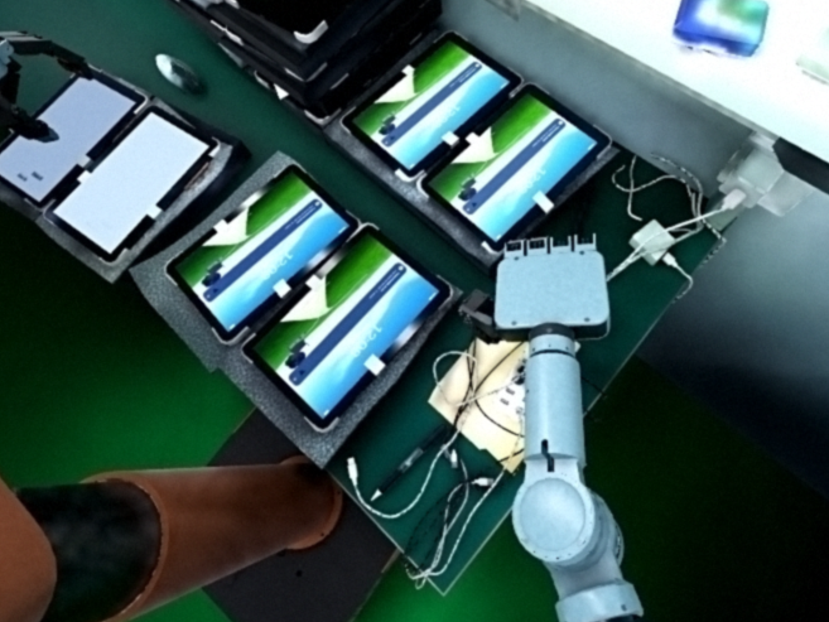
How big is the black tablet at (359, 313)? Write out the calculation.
Physical size ≈ 24.2 cm
Edge pixels: (281, 392), (415, 258)
Apparent size = sqrt((415 - 281)^2 + (392 - 258)^2) = 190 px
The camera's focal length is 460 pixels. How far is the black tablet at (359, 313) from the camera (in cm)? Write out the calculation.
Depth = focal length * physical size / apparent size = 460 * 24.2 / 190 = 58.6 cm
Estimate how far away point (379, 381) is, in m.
0.58
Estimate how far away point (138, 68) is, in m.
0.87
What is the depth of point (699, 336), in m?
1.02
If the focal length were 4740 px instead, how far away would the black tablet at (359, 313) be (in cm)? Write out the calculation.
Depth = focal length * physical size / apparent size = 4740 * 24.2 / 190 = 603.7 cm
